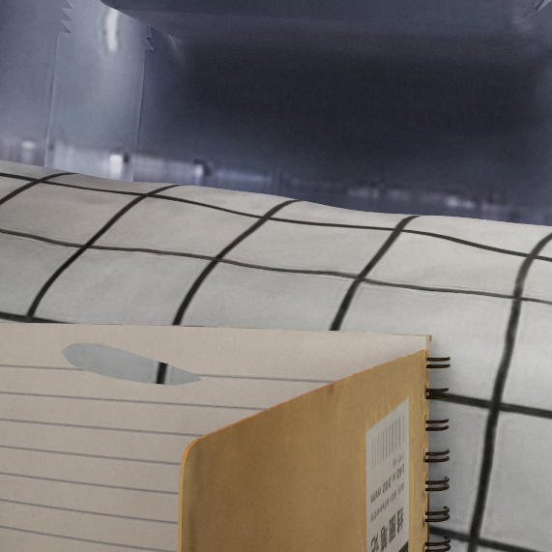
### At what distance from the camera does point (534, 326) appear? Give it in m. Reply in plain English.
Point (534, 326) is at a depth of 0.278 meters.

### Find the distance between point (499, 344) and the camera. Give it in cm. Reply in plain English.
The range from the camera to point (499, 344) is 27.6 centimeters.

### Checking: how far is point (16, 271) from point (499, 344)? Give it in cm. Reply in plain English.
The Euclidean distance from point (16, 271) to point (499, 344) measures 15.4 centimeters.

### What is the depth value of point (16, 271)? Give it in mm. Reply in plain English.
The camera sees point (16, 271) at a depth of 333 millimeters.

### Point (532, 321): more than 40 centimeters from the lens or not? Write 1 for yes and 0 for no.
0

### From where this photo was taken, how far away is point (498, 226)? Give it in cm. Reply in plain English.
Looking through the camera, point (498, 226) is about 33.1 centimeters away.

